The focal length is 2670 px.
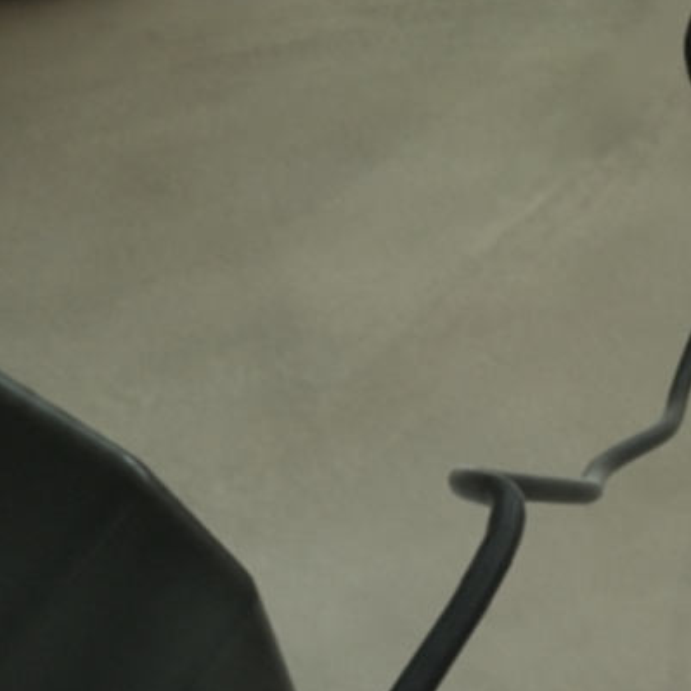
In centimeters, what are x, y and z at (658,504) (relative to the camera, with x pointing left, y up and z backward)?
(-6.3, -3.2, -53.5)

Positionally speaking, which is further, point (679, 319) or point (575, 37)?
point (575, 37)

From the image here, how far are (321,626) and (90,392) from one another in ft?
0.25

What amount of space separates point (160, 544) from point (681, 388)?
0.30 meters

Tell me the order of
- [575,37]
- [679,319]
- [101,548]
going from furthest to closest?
[575,37] → [679,319] → [101,548]

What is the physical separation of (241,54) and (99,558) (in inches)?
16.52

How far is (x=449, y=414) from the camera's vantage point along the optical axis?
1.809ft

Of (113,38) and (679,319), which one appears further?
(113,38)

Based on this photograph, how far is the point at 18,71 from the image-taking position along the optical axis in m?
0.61

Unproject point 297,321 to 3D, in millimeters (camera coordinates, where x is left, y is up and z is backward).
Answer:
(10, 5, -567)

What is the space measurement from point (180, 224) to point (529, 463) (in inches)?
3.84

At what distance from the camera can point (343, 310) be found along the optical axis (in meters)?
0.57

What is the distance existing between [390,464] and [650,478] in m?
0.05

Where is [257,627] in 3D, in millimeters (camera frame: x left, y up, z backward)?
(7, -21, -203)

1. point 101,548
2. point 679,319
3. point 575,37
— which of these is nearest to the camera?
point 101,548

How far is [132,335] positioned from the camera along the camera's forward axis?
57.0 cm

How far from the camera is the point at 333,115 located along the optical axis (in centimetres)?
59.3

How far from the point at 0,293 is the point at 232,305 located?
0.05m

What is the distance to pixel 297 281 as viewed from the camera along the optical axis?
0.57 m

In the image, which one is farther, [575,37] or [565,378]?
[575,37]

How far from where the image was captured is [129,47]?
0.61 meters

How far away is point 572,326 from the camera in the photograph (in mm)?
559

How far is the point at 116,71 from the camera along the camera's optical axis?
606mm
